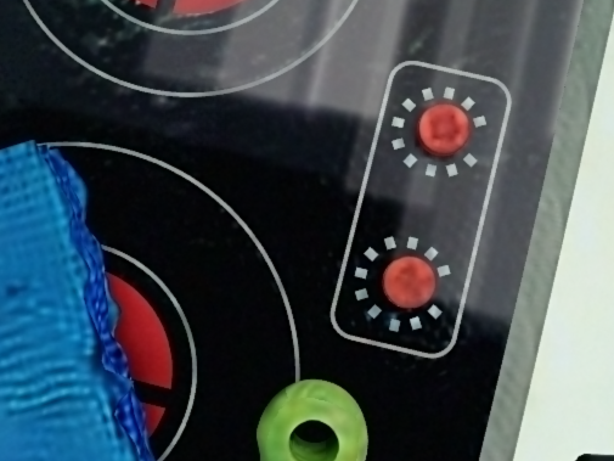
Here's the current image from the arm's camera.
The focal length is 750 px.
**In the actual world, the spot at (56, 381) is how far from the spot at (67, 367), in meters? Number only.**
0.004

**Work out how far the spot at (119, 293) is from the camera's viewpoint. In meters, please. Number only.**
0.175

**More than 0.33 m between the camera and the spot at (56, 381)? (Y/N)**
N

